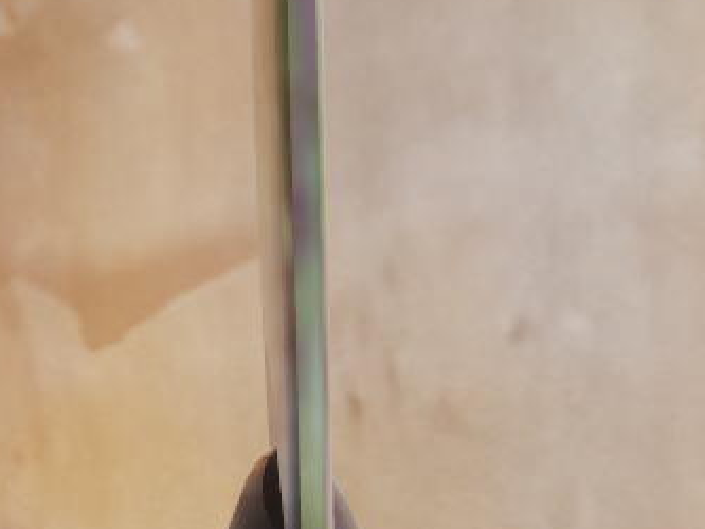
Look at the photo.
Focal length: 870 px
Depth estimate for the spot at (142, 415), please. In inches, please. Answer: 7.1 inches.
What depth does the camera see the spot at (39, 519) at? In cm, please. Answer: 19.2 centimetres.
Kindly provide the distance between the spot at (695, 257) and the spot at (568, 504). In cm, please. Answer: 5.4 centimetres.
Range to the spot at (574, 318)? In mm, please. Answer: 162 millimetres.
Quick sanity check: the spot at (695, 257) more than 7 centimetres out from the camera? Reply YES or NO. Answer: YES.
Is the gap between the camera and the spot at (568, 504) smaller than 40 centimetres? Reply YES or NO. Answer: YES.
